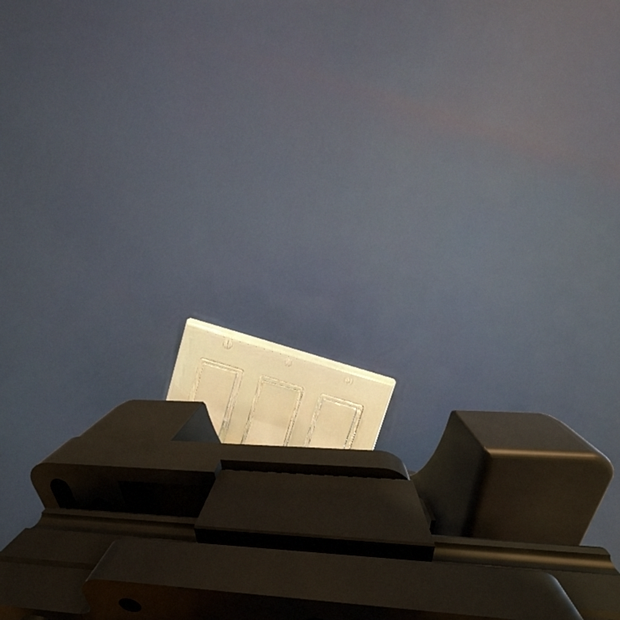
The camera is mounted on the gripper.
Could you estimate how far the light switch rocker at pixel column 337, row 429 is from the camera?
Approx. 17.2 cm.

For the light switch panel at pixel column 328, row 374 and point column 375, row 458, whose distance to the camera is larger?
The light switch panel at pixel column 328, row 374.

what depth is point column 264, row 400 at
Approx. 17.2 cm.

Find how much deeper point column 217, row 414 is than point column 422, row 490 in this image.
Approx. 11.2 cm.

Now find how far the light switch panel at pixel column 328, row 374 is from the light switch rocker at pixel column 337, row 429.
Approx. 4.2 cm.

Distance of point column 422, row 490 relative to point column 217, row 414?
Approx. 15.1 cm.

